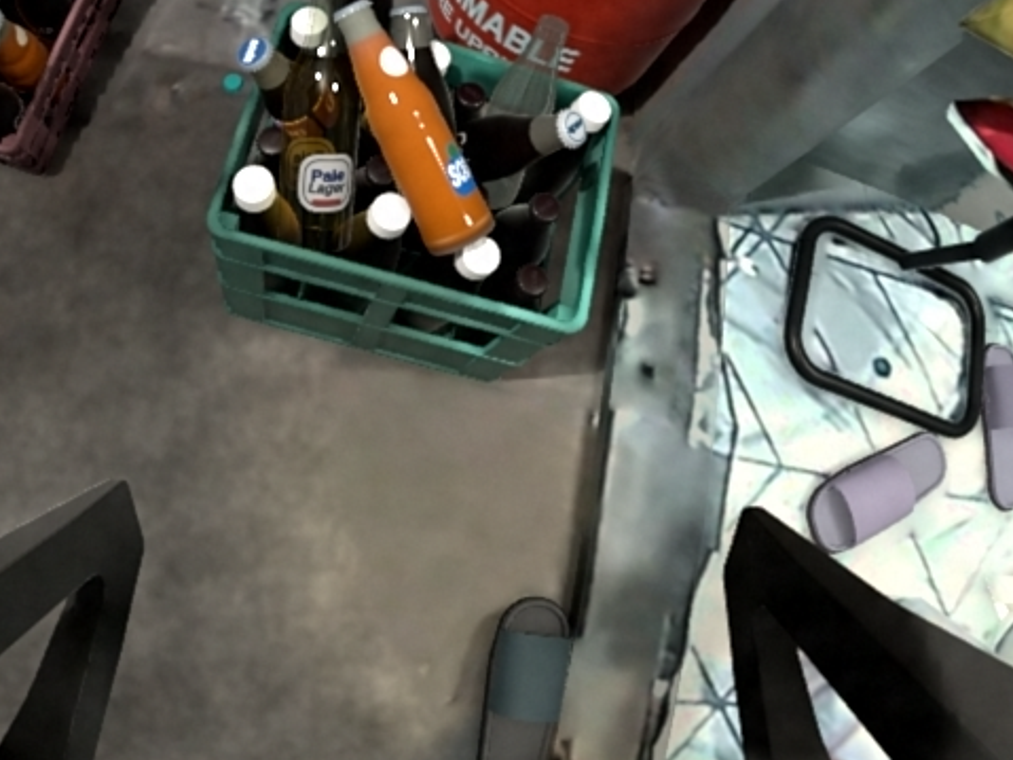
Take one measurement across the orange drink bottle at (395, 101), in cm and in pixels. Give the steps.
Actual span ≈ 19.1 cm
Edge pixels: (353, 13), (466, 247)
Apparent span = √((466 - 353)² + (247 - 13)²) = 260 px
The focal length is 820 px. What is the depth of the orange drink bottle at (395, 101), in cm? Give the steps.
Distance = focal length · actual span / apparent span = 820 · 19.1 / 260 = 60.2 cm
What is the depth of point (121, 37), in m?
0.898
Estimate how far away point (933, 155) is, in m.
0.921
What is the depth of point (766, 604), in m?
0.096
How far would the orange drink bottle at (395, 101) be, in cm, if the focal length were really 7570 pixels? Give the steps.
Distance = focal length · actual span / apparent span = 7570 · 19.1 / 260 = 556.1 cm
